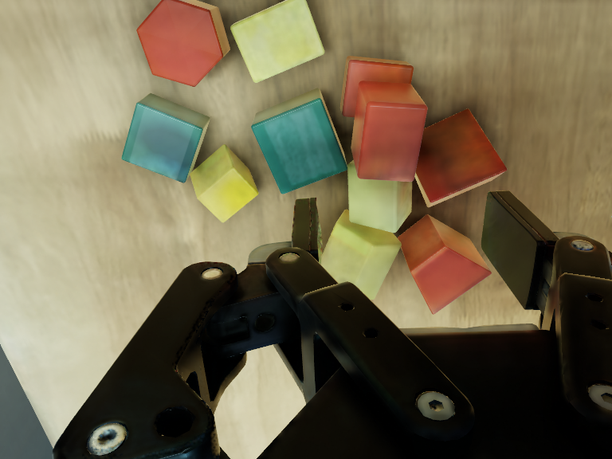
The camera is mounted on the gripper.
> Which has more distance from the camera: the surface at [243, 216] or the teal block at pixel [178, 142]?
surface at [243, 216]
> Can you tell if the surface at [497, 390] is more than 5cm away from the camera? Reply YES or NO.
YES.
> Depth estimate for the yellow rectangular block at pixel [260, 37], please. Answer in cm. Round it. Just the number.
23
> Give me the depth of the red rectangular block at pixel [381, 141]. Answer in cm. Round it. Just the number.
22
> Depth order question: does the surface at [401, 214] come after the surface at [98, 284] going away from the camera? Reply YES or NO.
NO.
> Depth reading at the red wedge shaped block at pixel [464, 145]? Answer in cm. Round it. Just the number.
26
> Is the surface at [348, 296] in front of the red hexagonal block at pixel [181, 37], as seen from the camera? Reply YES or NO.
YES.
